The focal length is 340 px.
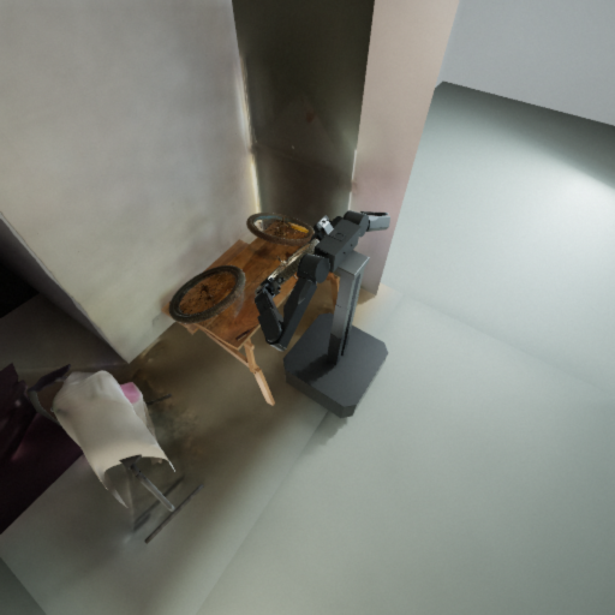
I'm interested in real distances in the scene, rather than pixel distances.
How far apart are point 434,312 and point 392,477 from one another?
4.800 feet

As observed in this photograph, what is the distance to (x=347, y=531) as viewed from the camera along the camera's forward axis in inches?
80.95

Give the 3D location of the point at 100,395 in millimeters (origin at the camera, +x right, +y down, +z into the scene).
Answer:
(-1066, 454, 1765)

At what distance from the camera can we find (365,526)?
2073 millimetres

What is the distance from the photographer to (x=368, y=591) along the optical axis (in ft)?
6.204

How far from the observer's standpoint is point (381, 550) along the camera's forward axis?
2.004m

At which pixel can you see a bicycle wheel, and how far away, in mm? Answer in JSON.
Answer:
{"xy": [175, 309], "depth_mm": 2056}

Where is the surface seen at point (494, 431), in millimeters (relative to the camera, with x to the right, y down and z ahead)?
(1329, 884, 2441)

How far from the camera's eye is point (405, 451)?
92.30 inches

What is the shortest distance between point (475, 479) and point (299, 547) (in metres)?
1.200

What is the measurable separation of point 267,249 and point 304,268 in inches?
37.54

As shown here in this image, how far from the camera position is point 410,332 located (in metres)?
2.933

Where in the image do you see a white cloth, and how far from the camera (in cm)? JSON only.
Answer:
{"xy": [121, 431], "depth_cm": 163.1}

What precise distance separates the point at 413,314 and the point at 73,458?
274.9 centimetres

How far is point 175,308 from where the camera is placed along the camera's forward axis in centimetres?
206.7

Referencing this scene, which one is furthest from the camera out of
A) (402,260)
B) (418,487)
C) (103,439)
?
(402,260)

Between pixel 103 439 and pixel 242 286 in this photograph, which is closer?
pixel 103 439

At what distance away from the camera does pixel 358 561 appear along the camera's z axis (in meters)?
1.970

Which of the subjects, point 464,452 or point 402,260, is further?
point 402,260
